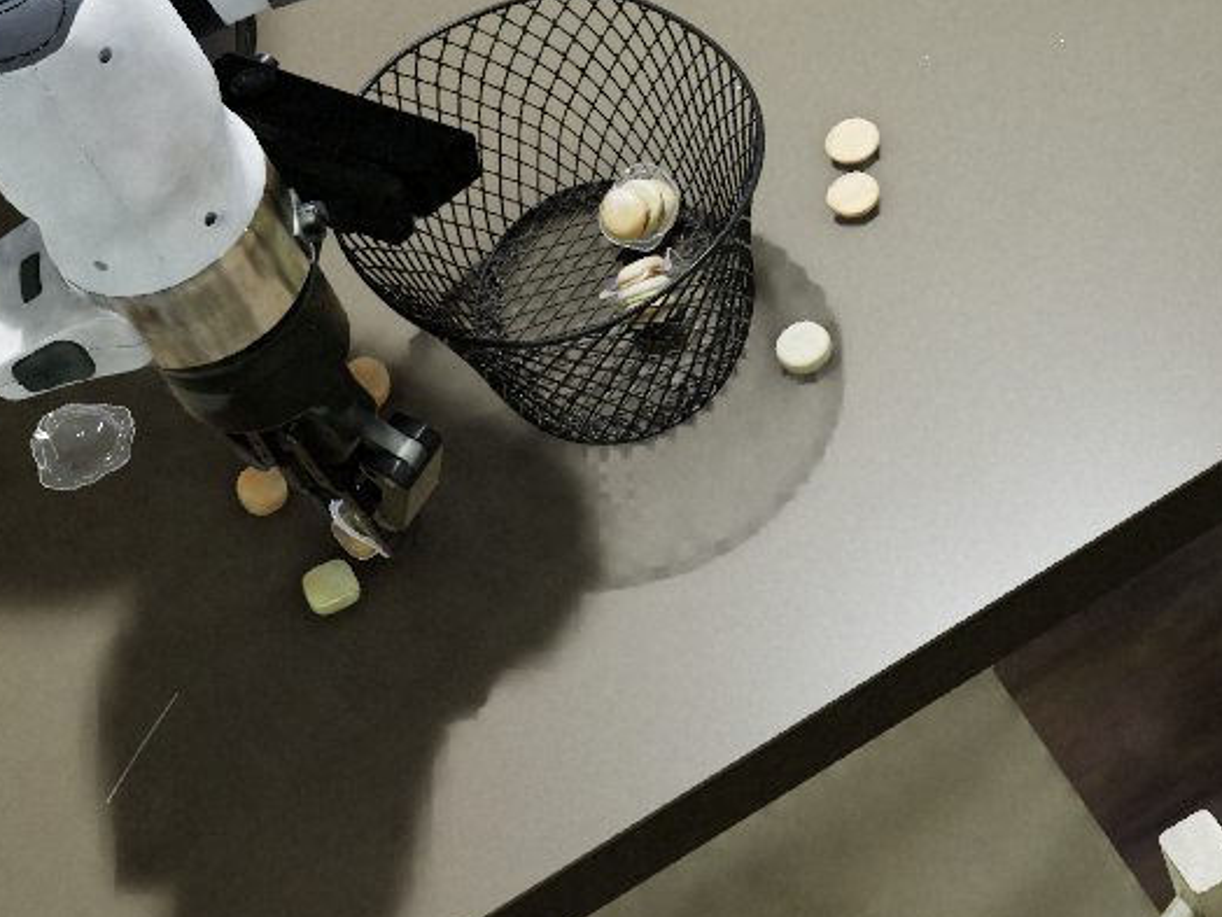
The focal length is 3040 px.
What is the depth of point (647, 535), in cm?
128.1
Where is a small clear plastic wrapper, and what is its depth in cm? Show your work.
Position in the image: (103, 432)
Endpoints: (32, 456), (132, 429)
Size in the image = √((132 - 32)² + (456 - 429)²) = 104 px
True size ≈ 4.9 cm
Distance from the camera = focal length · true size / size in the image = 3040 · 4.9 / 104 = 143.2 cm
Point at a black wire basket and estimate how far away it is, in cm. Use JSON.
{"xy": [738, 227], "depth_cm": 123.5}
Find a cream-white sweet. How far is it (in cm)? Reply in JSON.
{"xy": [796, 341], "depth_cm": 130.1}
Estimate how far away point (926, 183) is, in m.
1.34
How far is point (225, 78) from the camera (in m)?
1.22
